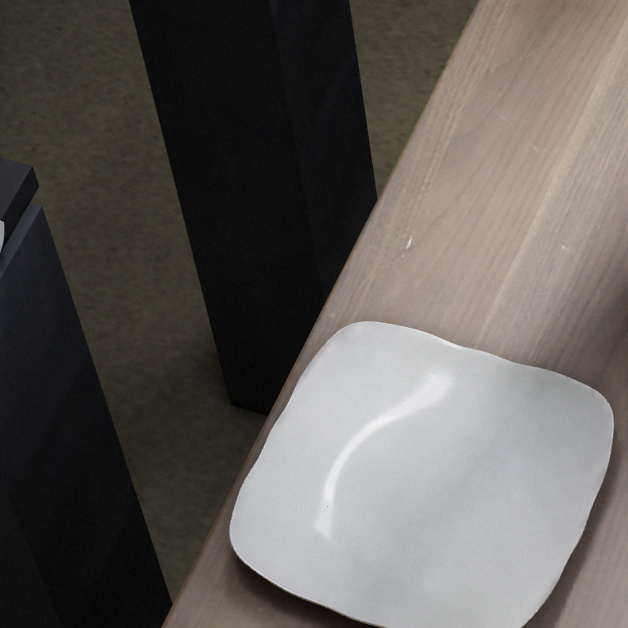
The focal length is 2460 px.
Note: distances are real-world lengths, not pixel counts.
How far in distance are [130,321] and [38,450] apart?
2.962 feet

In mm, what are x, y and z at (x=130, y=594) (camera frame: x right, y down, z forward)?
(-158, 241, 2125)

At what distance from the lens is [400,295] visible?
1667mm

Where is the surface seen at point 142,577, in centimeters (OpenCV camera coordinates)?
(-14.9, 22.9, 214.3)

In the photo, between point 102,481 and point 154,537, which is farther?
point 154,537

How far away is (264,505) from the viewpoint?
5.131ft

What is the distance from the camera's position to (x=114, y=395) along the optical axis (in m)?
2.700

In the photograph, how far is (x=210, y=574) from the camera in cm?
156.0

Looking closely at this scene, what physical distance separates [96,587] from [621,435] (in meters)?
0.614

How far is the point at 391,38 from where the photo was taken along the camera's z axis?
2.951m

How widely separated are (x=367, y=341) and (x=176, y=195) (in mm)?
1251

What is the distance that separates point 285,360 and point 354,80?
35.2cm

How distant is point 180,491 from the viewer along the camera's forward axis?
8.597 feet

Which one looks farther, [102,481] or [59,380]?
[102,481]

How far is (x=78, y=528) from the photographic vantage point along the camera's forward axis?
1972 millimetres

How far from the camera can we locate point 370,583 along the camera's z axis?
1.532m

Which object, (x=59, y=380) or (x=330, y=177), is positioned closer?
(x=59, y=380)
